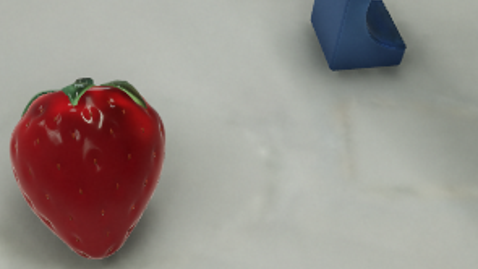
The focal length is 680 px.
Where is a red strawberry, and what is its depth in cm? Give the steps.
Location: (91, 175)
Edge pixels: (43, 221), (134, 86)
Span in the image = √((134 - 43)² + (221 - 86)²) = 163 px
Physical span ≈ 4.1 cm
Distance from the camera = focal length × physical span / span in the image = 680 × 4.1 / 163 = 17.1 cm
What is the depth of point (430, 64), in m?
0.27
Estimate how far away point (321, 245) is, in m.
0.20
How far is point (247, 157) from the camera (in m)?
0.22
